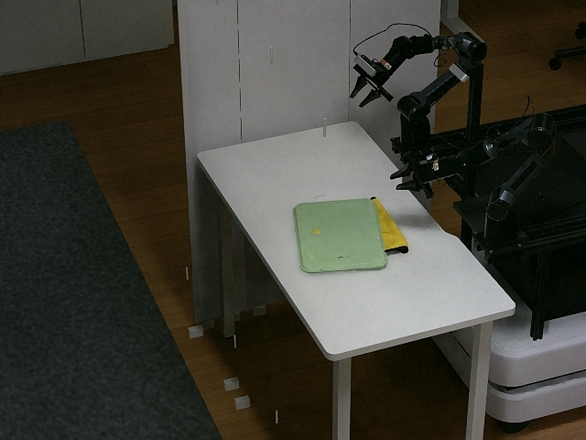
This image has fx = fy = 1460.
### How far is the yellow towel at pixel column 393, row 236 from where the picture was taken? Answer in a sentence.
I'd say 4.46 metres.

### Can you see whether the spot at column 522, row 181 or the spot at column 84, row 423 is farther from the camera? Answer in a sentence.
That's the spot at column 84, row 423.

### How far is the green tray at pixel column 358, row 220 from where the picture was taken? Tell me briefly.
About 4.53 metres.

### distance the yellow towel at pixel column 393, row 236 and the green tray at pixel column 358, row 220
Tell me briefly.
Just about 0.13 metres.

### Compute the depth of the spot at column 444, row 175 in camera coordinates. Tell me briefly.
4.26 metres, roughly.

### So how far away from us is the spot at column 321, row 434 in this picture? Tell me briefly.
4.86 metres from the camera.

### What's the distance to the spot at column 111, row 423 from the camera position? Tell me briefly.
Roughly 4.90 metres.

